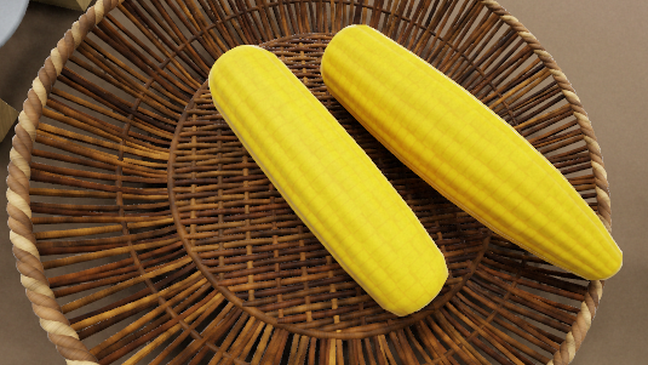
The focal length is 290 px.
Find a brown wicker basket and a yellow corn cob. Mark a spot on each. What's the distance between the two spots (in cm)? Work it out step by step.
Brown wicker basket: pixel (225, 204), depth ≈ 16.0 cm
Yellow corn cob: pixel (353, 63), depth ≈ 15.4 cm
Offset in the image plane ≈ 10.1 cm
Depth offset = 16.0 - 15.4 = 0.6 cm
Straight-line distance = √(offset in the image plane² + depth offset²) = √(10.1² + 0.6²) = 10.1 cm
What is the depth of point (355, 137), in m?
0.188
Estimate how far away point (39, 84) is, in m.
0.121
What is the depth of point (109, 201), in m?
0.156
